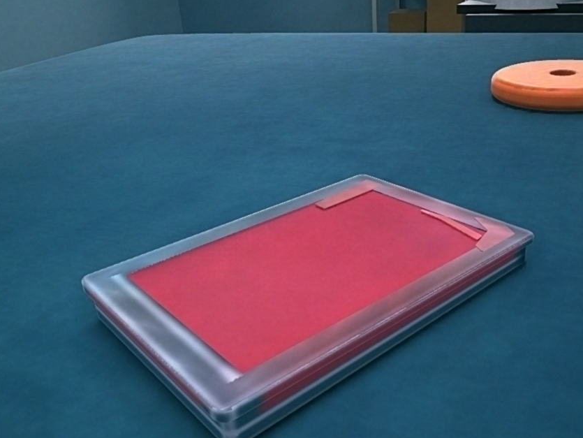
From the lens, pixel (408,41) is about 618 millimeters away.
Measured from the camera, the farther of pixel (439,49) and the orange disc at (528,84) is pixel (439,49).
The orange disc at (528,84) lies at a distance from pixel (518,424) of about 279 millimeters.
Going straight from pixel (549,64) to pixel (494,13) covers 372 millimeters.
